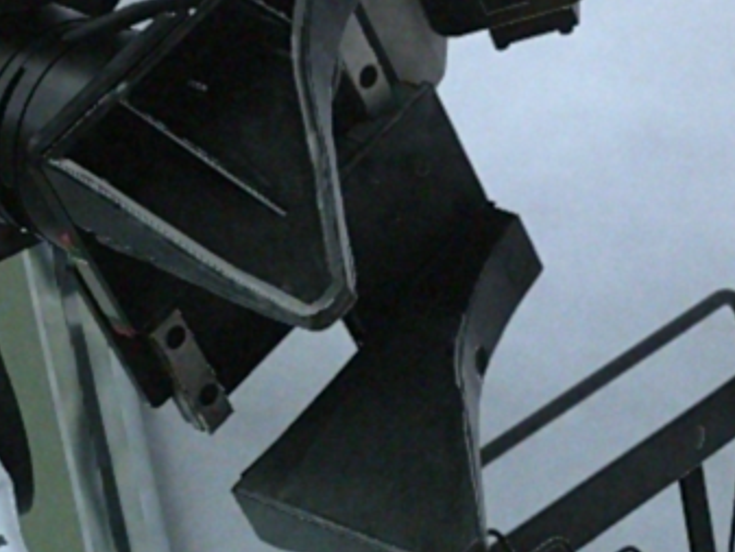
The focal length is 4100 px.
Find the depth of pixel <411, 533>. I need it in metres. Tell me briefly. Around 0.937 meters.
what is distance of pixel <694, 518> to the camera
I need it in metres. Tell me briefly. Roughly 1.194 meters from the viewpoint.
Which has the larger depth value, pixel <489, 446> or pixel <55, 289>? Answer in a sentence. My answer is pixel <55, 289>.
